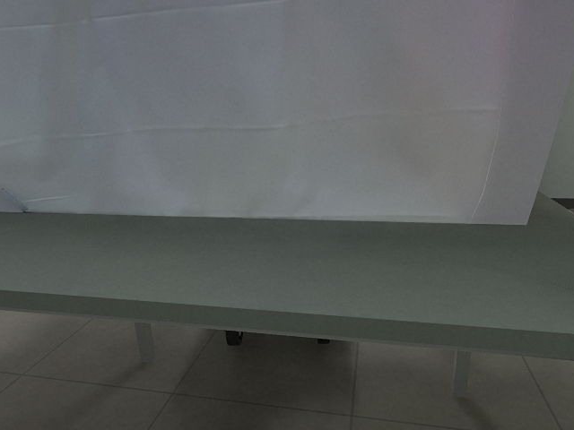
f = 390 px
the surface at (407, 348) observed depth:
150.3 centimeters
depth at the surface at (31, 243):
64.4 centimeters
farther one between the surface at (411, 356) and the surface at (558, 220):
the surface at (411, 356)
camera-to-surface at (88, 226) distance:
71.7 centimeters
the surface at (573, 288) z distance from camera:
42.7 centimeters
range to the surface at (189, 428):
119.3 centimeters
